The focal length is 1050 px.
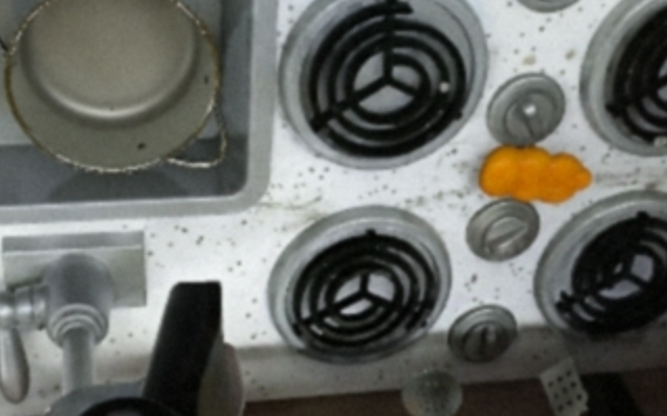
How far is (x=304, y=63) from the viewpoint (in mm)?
652

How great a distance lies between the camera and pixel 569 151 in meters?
0.736

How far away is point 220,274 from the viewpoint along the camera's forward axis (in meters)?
0.730

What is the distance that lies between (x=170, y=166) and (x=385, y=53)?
0.558 ft

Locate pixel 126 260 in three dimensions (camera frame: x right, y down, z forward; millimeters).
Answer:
(-136, 34, 688)

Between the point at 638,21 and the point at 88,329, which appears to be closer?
the point at 88,329

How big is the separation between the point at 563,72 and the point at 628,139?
7.0cm

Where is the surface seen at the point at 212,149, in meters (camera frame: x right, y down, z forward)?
(-0.085, -0.041, 0.736)

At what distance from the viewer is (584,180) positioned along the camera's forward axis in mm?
722

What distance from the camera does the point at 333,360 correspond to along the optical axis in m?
0.778

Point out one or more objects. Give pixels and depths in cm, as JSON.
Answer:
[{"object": "pot", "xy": [70, 88], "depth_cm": 70.4}, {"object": "hanging slotted turner", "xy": [565, 383], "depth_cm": 74.6}, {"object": "hanging utensil", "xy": [412, 385], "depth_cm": 73.7}, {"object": "tap spout", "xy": [80, 375], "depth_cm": 60.0}, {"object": "tap lever", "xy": [9, 375], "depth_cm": 66.5}]

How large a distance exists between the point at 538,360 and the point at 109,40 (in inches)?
16.27

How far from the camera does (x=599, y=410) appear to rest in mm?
820

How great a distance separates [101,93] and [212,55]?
0.104 meters

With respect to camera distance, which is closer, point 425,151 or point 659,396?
point 425,151

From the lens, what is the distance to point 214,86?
66.0 centimetres

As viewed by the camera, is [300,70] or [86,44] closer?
[300,70]

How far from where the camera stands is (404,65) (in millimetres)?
654
